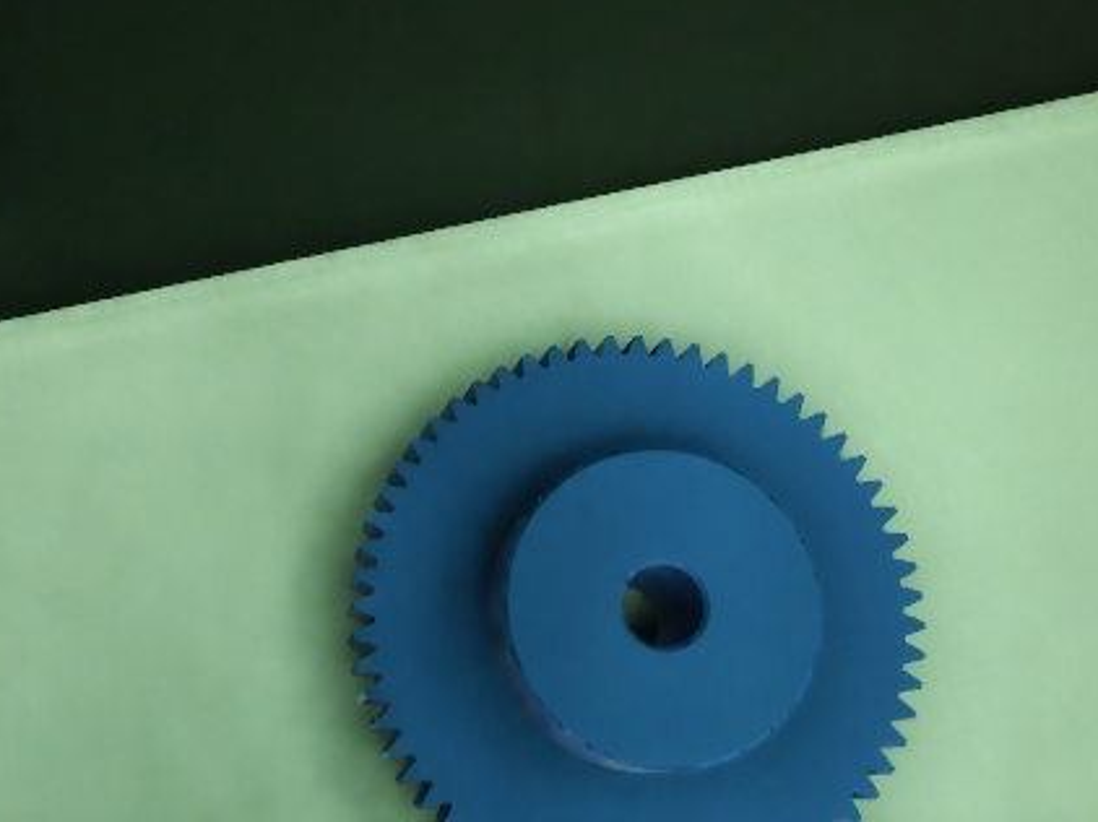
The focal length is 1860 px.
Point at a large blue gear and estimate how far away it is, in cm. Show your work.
Pixel: (532, 469)
Edge pixels: (351, 578), (902, 578)
Apparent span = 902 − 351 = 551 px
Physical span ≈ 6.0 cm
Distance from the camera = focal length × physical span ÷ apparent span = 1860 × 6.0 ÷ 551 = 20.3 cm
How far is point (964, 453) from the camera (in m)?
0.22
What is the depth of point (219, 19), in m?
0.23
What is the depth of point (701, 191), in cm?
22.3
